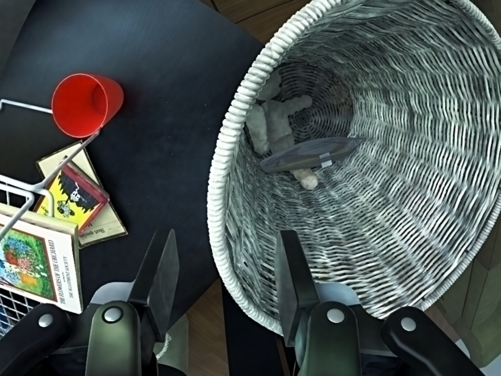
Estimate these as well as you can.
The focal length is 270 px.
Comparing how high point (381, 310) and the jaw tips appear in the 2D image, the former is lower.
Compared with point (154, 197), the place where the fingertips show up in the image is lower.
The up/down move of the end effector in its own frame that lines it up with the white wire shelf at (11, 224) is 30 mm down.
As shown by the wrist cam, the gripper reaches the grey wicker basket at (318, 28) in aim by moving up.
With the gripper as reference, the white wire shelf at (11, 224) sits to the left.
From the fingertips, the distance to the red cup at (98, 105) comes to 352 mm.
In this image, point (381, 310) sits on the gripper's right.
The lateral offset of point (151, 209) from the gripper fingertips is 134 mm to the left.
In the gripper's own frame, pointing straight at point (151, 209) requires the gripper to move down.
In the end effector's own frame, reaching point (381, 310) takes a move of 147 mm to the right, 128 mm down and 58 mm forward.
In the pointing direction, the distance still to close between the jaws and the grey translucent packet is 241 mm.
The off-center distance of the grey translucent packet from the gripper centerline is 117 mm to the right.
